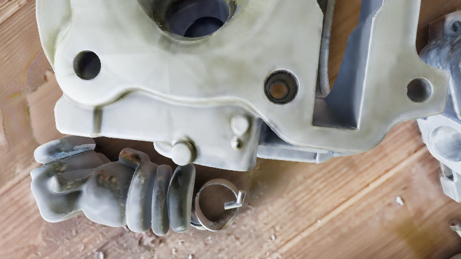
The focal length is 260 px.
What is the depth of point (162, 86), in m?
0.078
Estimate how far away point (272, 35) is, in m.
0.074
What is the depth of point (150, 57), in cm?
7.8
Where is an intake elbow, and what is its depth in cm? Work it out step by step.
Location: (157, 192)
Opposite edges: (30, 174), (243, 200)
Apparent span = sqrt((243 - 30)^2 + (200 - 174)^2) = 215 px
True span ≈ 11.6 cm
Depth = focal length * true span / apparent span = 260 * 11.6 / 215 = 14.0 cm
